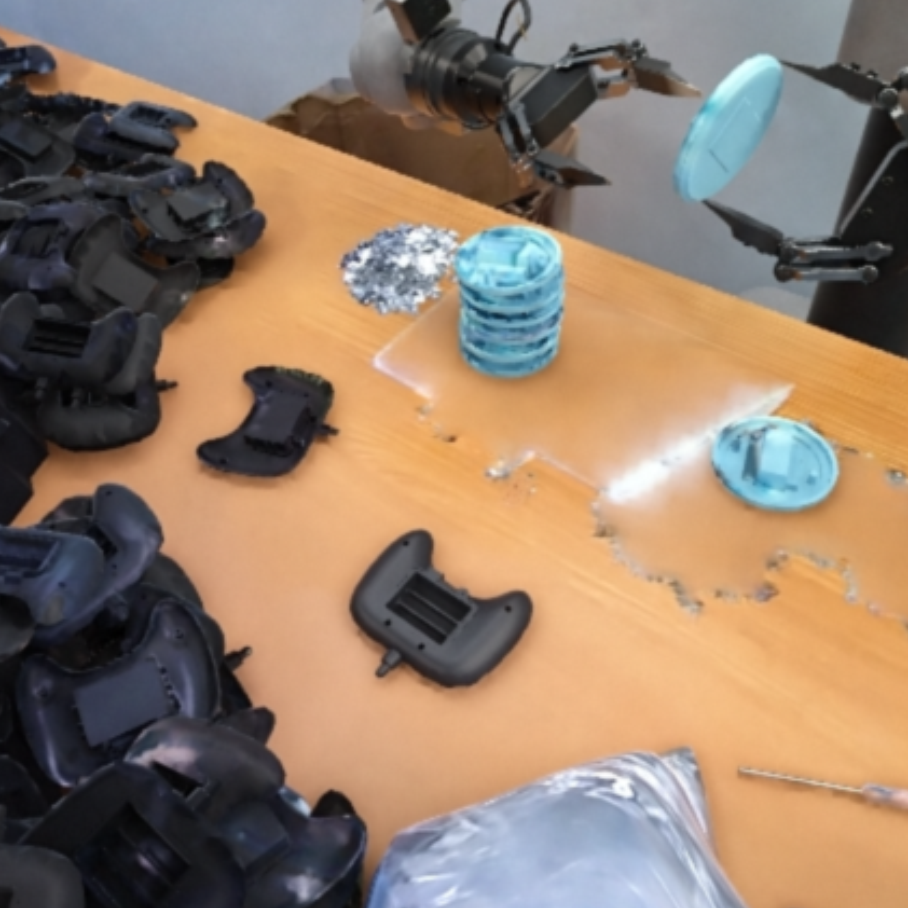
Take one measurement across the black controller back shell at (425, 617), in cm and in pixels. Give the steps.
Physical size ≈ 11.6 cm
Endpoints: (361, 578), (500, 664)
Apparent size = √((500 - 361)² + (664 - 578)²) = 163 px
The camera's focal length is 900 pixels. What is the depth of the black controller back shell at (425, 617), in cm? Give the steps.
Distance from the camera = focal length × physical size / apparent size = 900 × 11.6 / 163 = 64.0 cm
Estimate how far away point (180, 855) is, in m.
0.470
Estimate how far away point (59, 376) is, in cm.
75.9
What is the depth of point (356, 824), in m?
0.502
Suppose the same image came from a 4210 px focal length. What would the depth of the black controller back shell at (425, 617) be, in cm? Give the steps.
Distance from the camera = focal length × physical size / apparent size = 4210 × 11.6 / 163 = 299.6 cm
